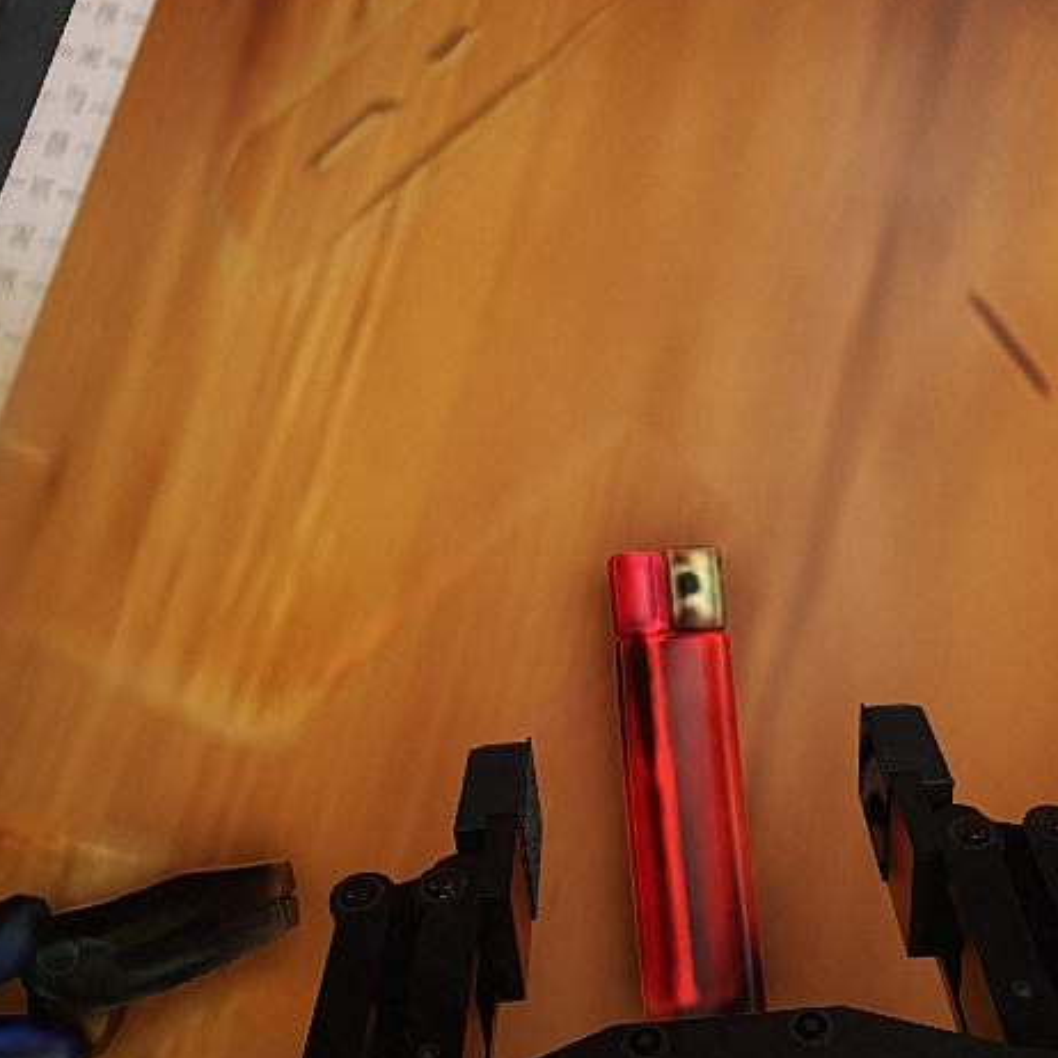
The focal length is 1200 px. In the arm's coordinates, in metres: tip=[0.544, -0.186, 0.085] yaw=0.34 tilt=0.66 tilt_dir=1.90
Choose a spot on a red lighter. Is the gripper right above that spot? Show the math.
Red lighter: pixel (669, 804)
Going straight down, the gripper lands at: (693, 752)
Gap right in the picture ≈ -0.004 m
Gap up in the picture ≈ -0.008 m
Picture right, in the arm's axes = (cos(yaw), sin(yaw)) = (cos(0.34), sin(0.34)) = (0.943, 0.333)
Picture up, in the arm's axes = (-sin(yaw), cos(yaw)) = (-0.333, 0.943)
Move = gap right * picture right + gap up * picture up = -0.004 * (0.943, 0.333) + (-0.008) * (-0.333, 0.943) = (-0.001, -0.009) m
Target = tip + move = (0.544, -0.186) + (-0.001, -0.009) = (0.543, -0.195) m
Distance to move = sqrt((-0.001)^2 + (-0.009)^2) = 0.009 m
Lined up (within 0.02 m)? 0.009 < 0.02, so yes
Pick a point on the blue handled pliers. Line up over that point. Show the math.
Blue handled pliers: pixel (168, 917)
Going straight down, the gripper lands at: (693, 752)
Gap right in the picture ≈ -0.090 m
Gap up in the picture ≈ -0.018 m
Picture right, in the arm's axes = (cos(yaw), sin(yaw)) = (cos(0.34), sin(0.34)) = (0.943, 0.333)
Picture up, in the arm's axes = (-sin(yaw), cos(yaw)) = (-0.333, 0.943)
Move = gap right * picture right + gap up * picture up = -0.090 * (0.943, 0.333) + (-0.018) * (-0.333, 0.943) = (-0.079, -0.047) m
Target = tip + move = (0.544, -0.186) + (-0.079, -0.047) = (0.465, -0.233) m
Distance to move = sqrt((-0.079)^2 + (-0.047)^2) = 0.092 m
Already lined up (within 0.02 m)? 0.092 >= 0.02, so no
